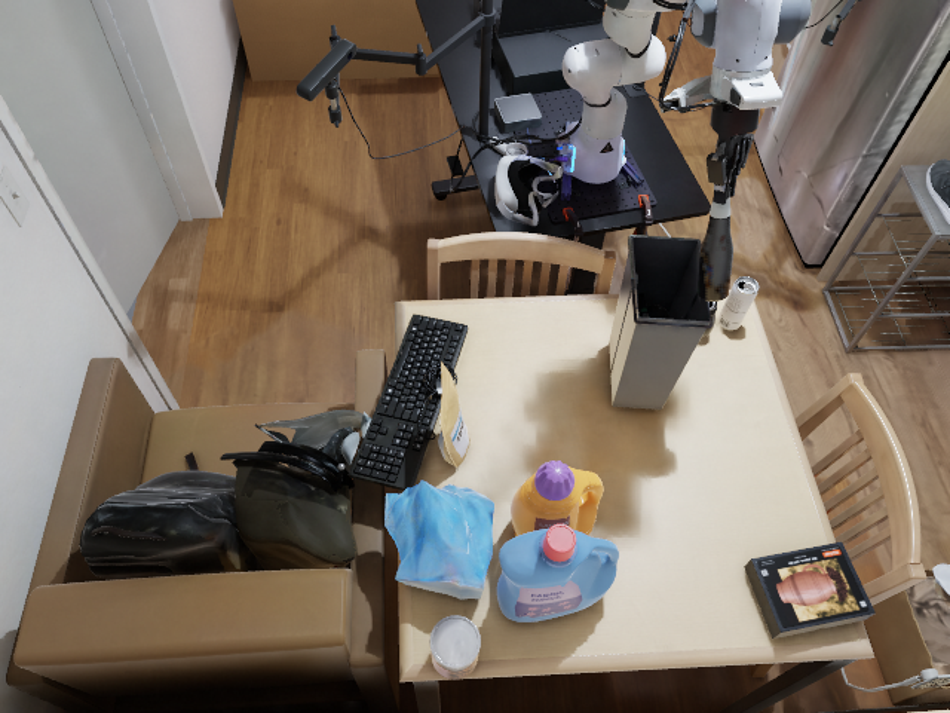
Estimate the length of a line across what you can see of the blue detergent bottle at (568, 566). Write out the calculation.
Physical size ≈ 23.5 cm
Edges: (497, 587), (618, 553)
Apparent size = sqrt((618 - 497)^2 + (587 - 553)^2) = 126 px
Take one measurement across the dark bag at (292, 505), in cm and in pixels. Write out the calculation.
Physical size ≈ 23.7 cm
Edges: (236, 508), (350, 503)
Apparent size = sqrt((350 - 236)^2 + (508 - 503)^2) = 114 px
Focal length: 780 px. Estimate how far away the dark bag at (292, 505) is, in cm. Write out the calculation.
Depth = focal length * physical size / apparent size = 780 * 23.7 / 114 = 162.2 cm
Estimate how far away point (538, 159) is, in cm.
212.3
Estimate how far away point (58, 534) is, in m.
1.665
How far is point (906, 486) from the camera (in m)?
1.569
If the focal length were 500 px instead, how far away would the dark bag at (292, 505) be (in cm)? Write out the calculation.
Depth = focal length * physical size / apparent size = 500 * 23.7 / 114 = 103.9 cm
